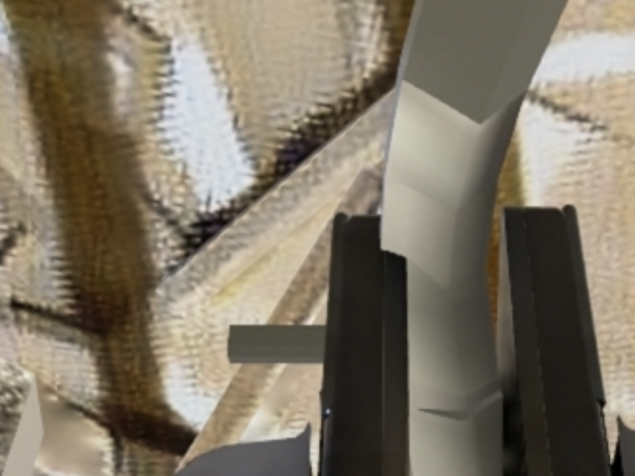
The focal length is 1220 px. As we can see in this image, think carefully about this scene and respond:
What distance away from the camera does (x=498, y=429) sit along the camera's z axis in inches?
4.49

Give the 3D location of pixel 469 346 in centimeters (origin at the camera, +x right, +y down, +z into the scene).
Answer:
(1.4, 1.0, 11.0)

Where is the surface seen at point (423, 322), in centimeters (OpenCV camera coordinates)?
(1.0, 0.8, 10.9)

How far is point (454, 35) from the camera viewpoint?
8.3 centimetres

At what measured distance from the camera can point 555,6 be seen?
8.0 centimetres

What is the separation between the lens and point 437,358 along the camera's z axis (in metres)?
0.110

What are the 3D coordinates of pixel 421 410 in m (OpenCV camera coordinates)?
(0.010, 0.016, 0.113)

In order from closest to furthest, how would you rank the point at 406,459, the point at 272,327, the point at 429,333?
the point at 406,459 < the point at 429,333 < the point at 272,327

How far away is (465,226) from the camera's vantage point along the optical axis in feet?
0.337

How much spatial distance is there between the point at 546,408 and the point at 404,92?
0.086 ft

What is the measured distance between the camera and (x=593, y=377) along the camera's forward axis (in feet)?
0.308

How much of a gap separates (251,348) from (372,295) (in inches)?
7.57

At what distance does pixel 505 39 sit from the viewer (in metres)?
0.080

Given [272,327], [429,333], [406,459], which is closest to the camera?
[406,459]

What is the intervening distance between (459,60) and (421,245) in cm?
2.4

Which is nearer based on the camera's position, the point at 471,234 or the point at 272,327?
the point at 471,234

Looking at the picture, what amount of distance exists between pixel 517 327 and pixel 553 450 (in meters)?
0.013

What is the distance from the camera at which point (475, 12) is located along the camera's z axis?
0.079 meters

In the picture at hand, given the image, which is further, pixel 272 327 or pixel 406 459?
pixel 272 327

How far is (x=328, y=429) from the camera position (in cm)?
9.4
